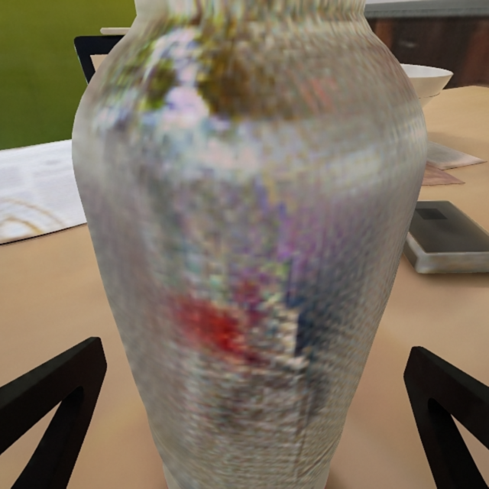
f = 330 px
Query: Does the end effector need a leftward or rightward shift to align with the pinkish brown paper slip at (445, 178)?
Result: right
Query: Is point (51, 230) on the gripper's right or left side?
Result: left
Query: How far is it, along the gripper's heading, from the fingertips to the pinkish brown paper slip at (445, 178)? Say it as you would aloud.
Result: thirty-four centimetres
Query: How far to the side of the end effector does point (19, 236) lie? Say it as you would aloud.
Result: left by twenty-one centimetres
Query: how far ahead along the gripper direction is point (19, 236)
Say it as you would aloud.
Result: eighteen centimetres
